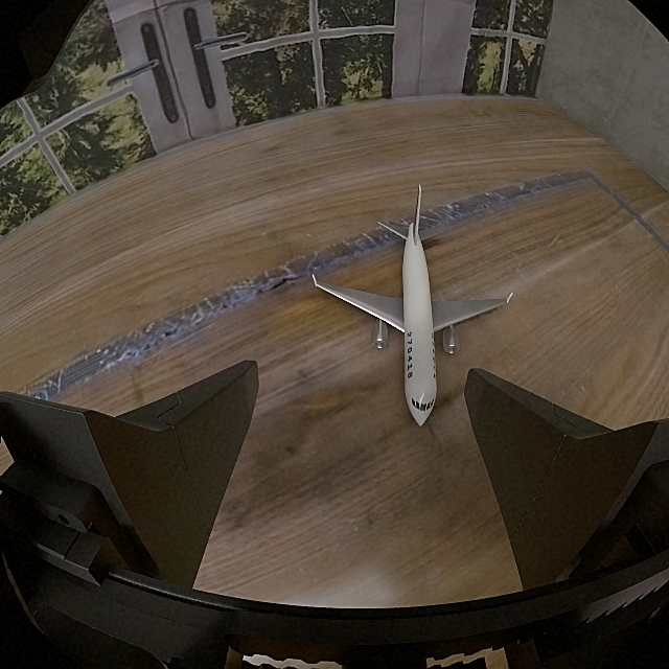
**What distance is the toy airplane near [421, 319] from the camera at (millimetres)?**
Approximately 184 millimetres.

**What distance is point [409, 381] from the camera at (millimetres)?**
Approximately 170 millimetres.

**What distance is point [479, 319] from the camera at (millimetres)?**
Approximately 213 millimetres.

**What distance is point [239, 552] from the camera at (millimetres)?**
Approximately 141 millimetres.

**What distance is point [517, 98] from the camera at (millimetres)?**
Approximately 482 millimetres.

